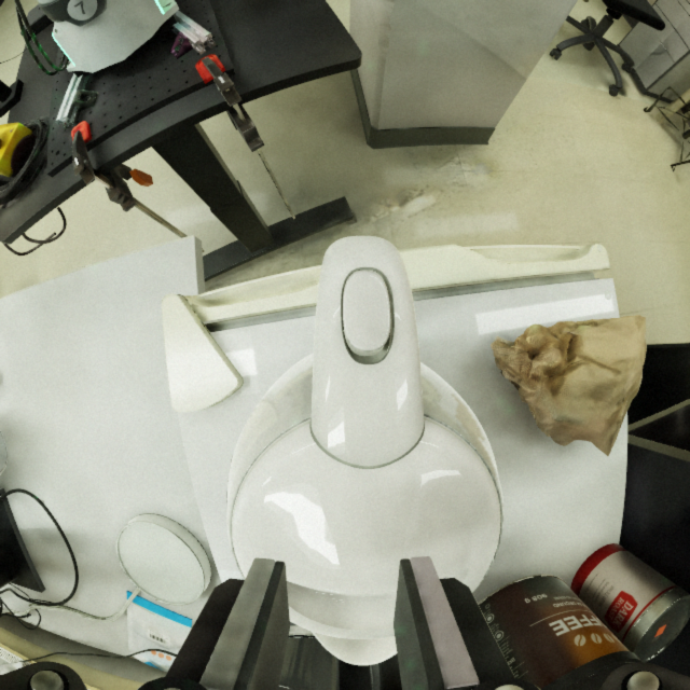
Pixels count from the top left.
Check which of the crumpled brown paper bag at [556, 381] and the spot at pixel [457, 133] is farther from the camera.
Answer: the spot at pixel [457, 133]
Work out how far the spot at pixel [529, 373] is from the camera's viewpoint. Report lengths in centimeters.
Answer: About 27.0 centimeters.
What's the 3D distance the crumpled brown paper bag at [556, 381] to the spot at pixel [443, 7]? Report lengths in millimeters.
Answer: Roughly 862 millimeters.
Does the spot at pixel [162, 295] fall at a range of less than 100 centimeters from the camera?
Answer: Yes
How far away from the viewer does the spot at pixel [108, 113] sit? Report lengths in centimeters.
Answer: I'd estimate 34.5 centimeters.
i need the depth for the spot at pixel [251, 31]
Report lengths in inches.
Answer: I'd estimate 14.1 inches.
